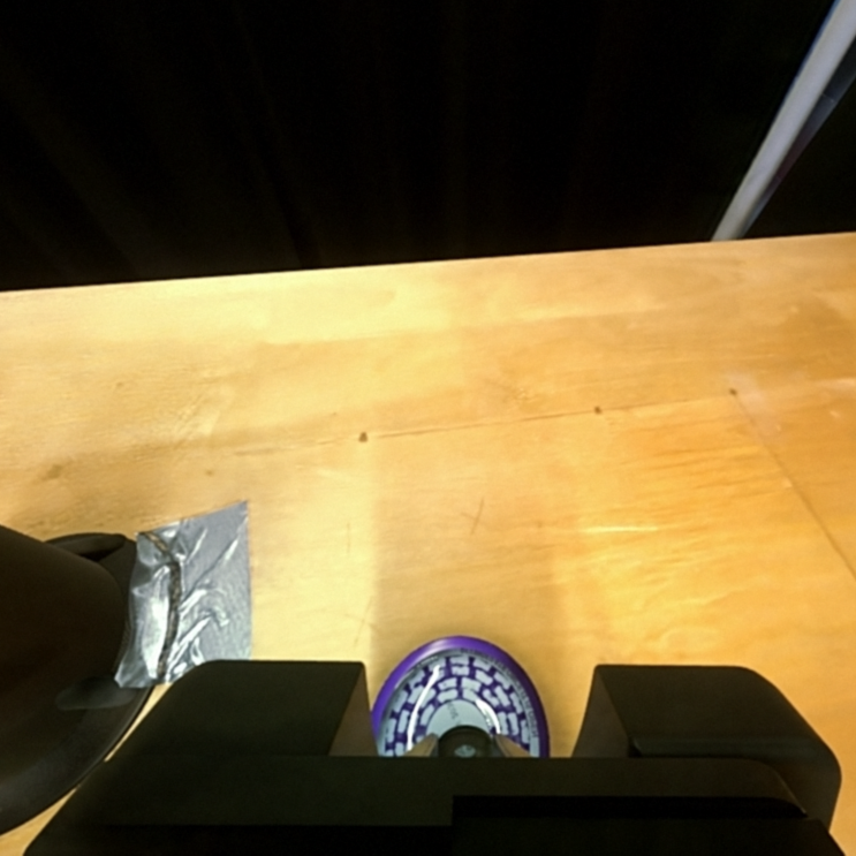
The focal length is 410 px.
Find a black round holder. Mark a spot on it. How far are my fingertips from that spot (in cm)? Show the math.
Where the fingertips would meet: pixel (463, 745), depth ≈ 13.2 cm
Black round holder: pixel (19, 734), depth ≈ 12.9 cm
Forward = object depth - fingertip depth = 12.9 - 13.2 = -0.3 cm
Right of the fingertips ≈ -13.8 cm
Down from the fingertips ≈ -0.6 cm
Straight-line distance = sqrt(forward^2 + right^2 + down^2) = sqrt((-0.3)^2 + (-13.8)^2 + (-0.6)^2) = 13.8 cm
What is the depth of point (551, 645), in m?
0.173
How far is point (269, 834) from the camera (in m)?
0.030
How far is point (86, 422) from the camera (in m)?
0.226
